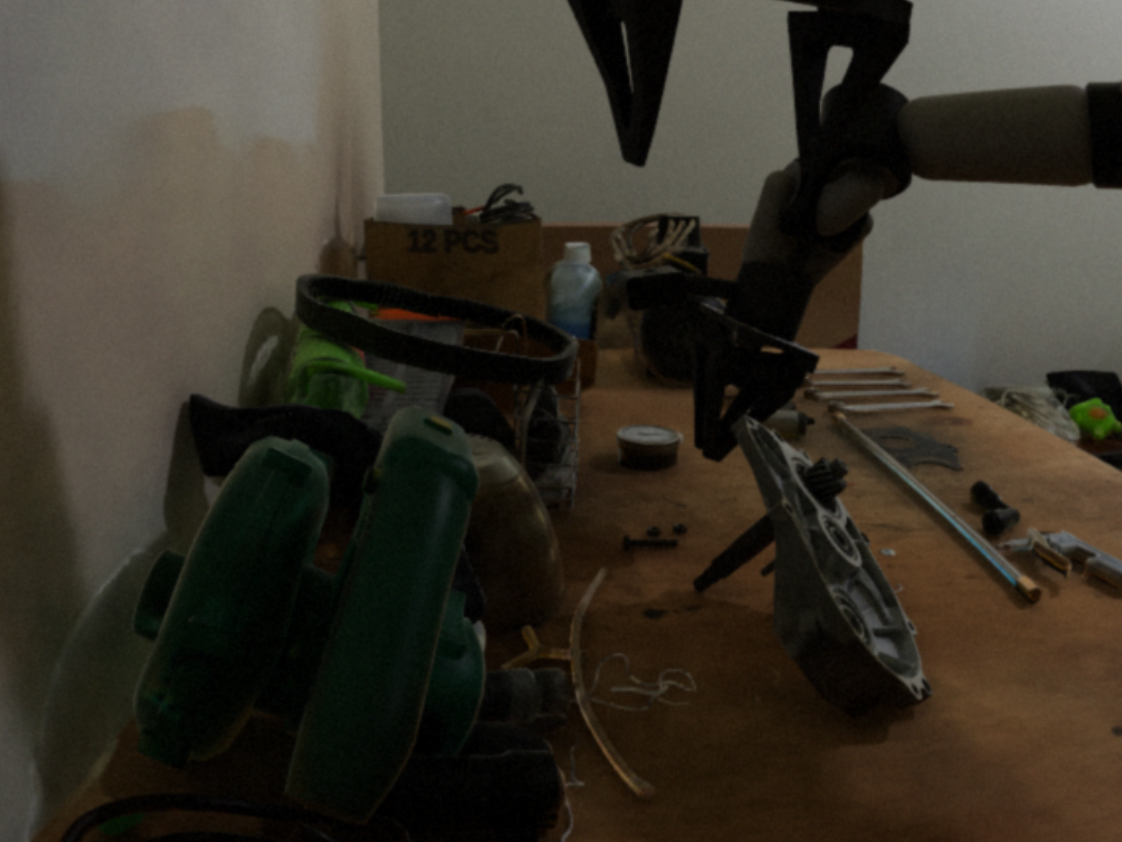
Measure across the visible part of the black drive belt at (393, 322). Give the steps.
Real span ≈ 22.2 cm
Endpoints: (295, 302), (574, 361)
Span in the image = √((574 − 295)² + (361 − 302)²) = 285 px
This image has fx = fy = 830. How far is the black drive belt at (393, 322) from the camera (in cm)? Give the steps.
Depth = focal length × real span / span in the image = 830 × 22.2 / 285 = 64.7 cm
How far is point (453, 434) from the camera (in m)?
0.318
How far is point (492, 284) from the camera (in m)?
0.943
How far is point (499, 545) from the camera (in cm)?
48.1
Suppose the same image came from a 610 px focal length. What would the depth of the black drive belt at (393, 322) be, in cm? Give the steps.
Depth = focal length × real span / span in the image = 610 × 22.2 / 285 = 47.5 cm
